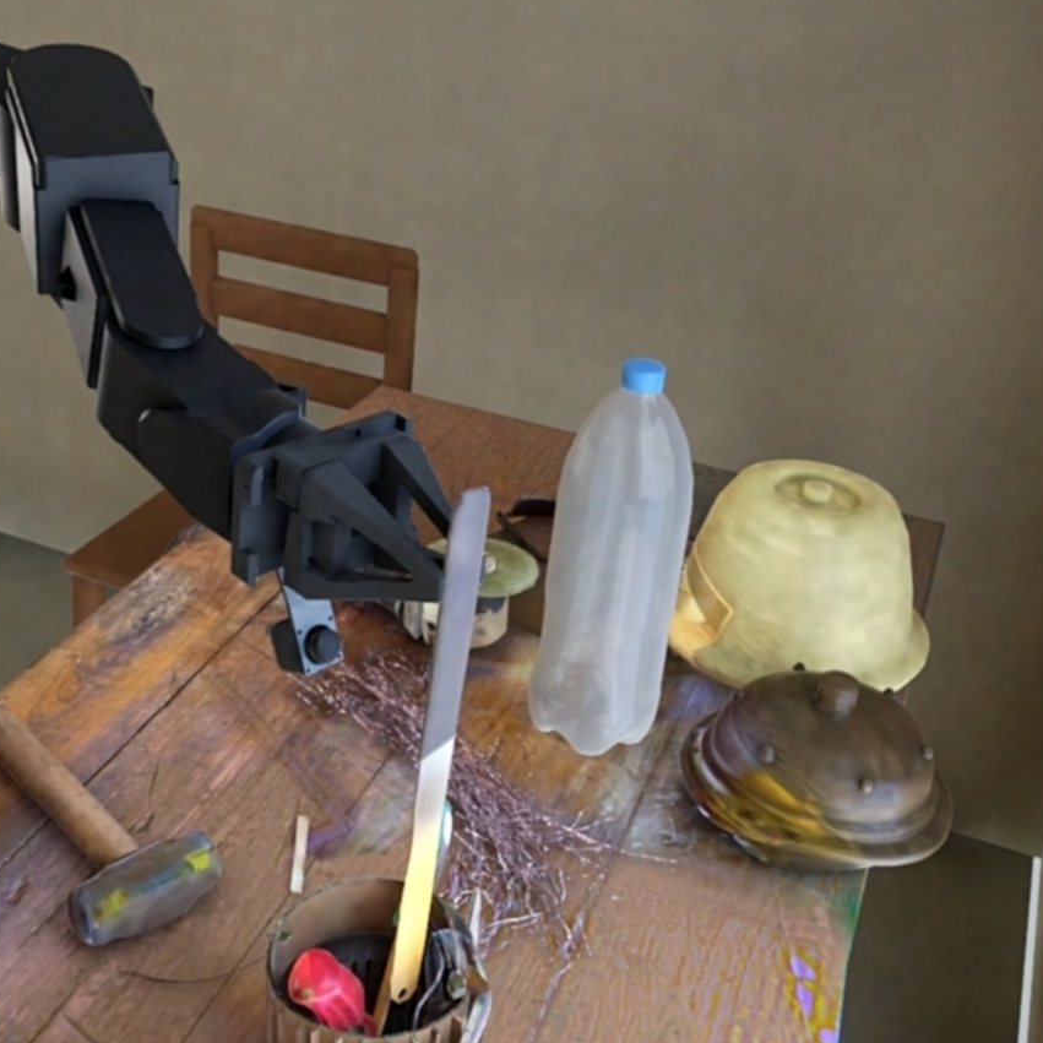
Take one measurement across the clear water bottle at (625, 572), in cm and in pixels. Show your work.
Physical span ~ 10.2 cm
Endpoints: (547, 561), (678, 581)
Apparent span = sqrt((678 - 547)**2 + (581 - 561)**2) = 133 px
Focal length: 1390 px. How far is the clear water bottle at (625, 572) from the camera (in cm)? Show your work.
Depth = focal length * physical span / apparent span = 1390 * 10.2 / 133 = 106.6 cm
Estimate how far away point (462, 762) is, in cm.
109.2
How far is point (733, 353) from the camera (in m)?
2.108
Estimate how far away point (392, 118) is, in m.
2.181
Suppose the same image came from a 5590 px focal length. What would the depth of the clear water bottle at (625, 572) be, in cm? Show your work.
Depth = focal length * physical span / apparent span = 5590 * 10.2 / 133 = 428.7 cm
